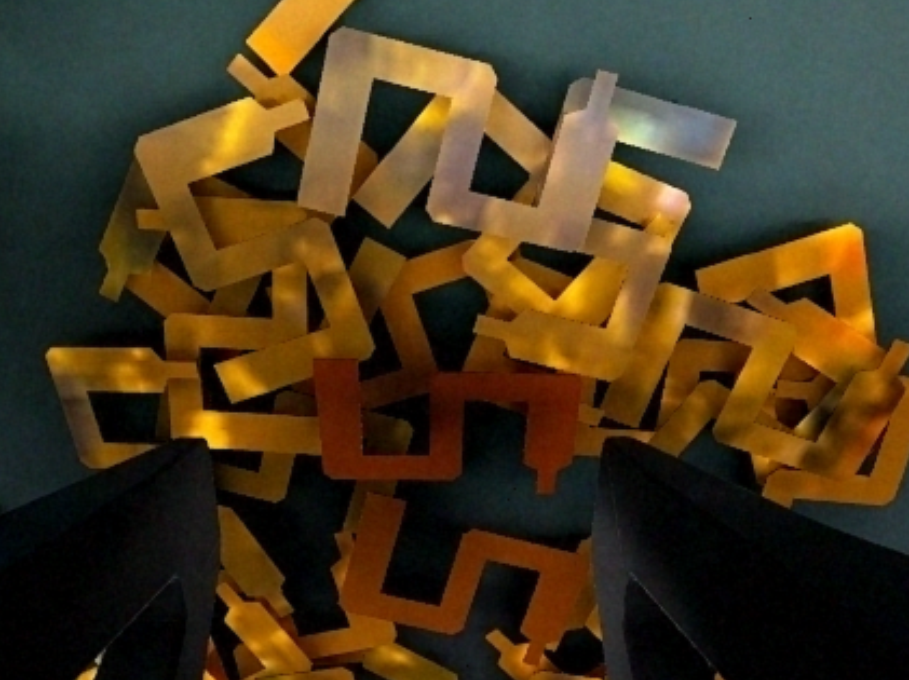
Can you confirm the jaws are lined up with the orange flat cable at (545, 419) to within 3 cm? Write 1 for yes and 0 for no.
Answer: 1
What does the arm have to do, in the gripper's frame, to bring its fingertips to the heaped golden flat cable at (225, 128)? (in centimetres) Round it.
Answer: 2 to the left; 3 up; 1 forward
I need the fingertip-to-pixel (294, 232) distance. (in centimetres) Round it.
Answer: 3
